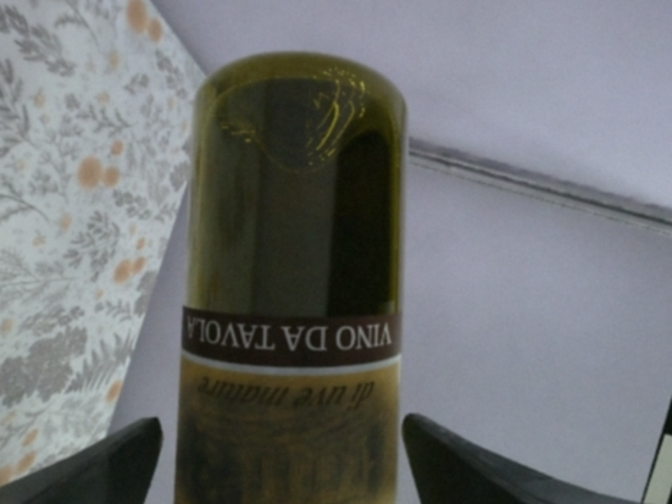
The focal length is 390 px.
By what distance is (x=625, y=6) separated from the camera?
1.108 ft

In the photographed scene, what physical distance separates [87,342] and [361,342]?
599mm

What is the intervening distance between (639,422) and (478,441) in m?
0.28

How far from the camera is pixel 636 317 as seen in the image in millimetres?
731

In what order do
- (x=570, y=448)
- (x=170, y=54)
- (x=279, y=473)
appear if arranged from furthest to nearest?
(x=570, y=448) → (x=170, y=54) → (x=279, y=473)

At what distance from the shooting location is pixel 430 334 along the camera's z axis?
0.74 meters

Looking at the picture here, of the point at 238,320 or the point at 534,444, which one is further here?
the point at 534,444

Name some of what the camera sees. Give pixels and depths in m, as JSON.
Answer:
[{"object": "green wine bottle", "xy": [302, 414], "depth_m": 0.098}]

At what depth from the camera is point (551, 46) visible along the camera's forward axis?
406mm

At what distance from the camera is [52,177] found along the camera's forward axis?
0.41 meters

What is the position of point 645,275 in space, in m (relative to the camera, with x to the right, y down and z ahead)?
(0.554, 0.044, 0.736)

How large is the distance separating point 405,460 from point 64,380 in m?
0.59

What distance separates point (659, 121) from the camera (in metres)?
0.47

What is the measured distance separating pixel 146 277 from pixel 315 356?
0.66m

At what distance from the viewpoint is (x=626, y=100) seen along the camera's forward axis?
454 mm

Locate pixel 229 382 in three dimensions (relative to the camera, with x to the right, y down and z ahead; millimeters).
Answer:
(-28, 34, 100)

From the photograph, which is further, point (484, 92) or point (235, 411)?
point (484, 92)

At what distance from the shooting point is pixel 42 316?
45.6 cm
